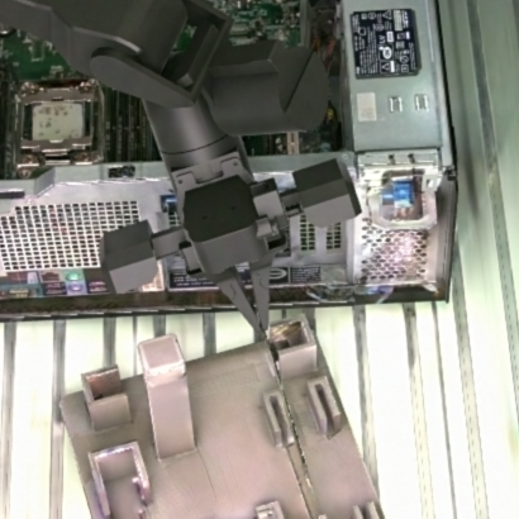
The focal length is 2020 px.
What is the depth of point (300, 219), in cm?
163.7
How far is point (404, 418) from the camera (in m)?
1.55
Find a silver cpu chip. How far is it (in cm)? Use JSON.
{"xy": [72, 124], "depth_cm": 169.5}
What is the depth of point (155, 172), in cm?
148.8
